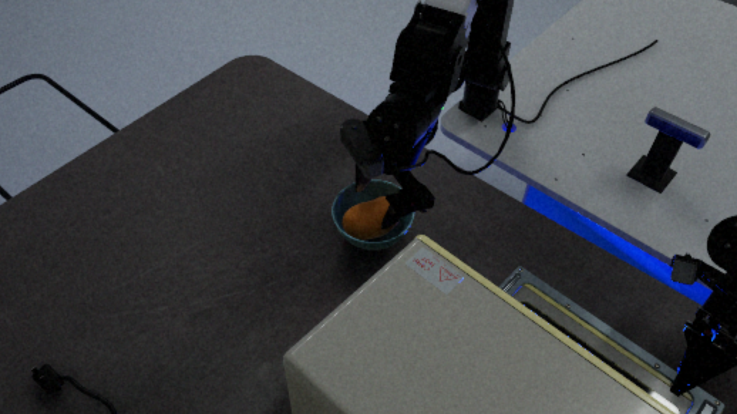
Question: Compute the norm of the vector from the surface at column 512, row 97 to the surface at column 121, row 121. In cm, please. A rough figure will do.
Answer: 179 cm

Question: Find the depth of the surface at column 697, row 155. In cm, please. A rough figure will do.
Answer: 105 cm

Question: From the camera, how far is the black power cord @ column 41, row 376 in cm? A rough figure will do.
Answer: 74 cm

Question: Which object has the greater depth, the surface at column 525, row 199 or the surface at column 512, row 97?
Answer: The surface at column 525, row 199

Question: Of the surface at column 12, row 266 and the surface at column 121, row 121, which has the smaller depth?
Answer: The surface at column 12, row 266

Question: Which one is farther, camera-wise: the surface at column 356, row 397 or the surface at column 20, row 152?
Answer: The surface at column 20, row 152

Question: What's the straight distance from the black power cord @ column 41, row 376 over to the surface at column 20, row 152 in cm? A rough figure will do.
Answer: 161 cm

